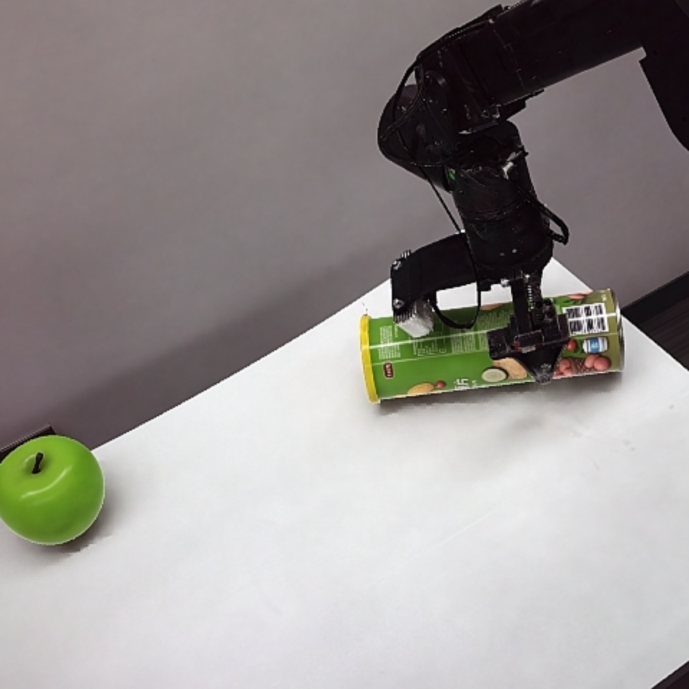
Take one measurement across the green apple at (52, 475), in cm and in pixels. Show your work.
Actual size ≈ 8.2 cm
Opposite edges: (52, 435), (52, 544)
Size in pixels = 544 - 435 = 109 px
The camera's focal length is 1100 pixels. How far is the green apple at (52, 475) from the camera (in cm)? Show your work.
Distance from the camera = focal length · actual size / size in pixels = 1100 · 8.2 / 109 = 82.8 cm
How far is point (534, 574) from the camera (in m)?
0.79
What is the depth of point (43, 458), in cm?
83.2
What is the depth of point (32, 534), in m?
0.82
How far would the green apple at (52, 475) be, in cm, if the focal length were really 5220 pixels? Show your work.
Distance from the camera = focal length · actual size / size in pixels = 5220 · 8.2 / 109 = 392.7 cm
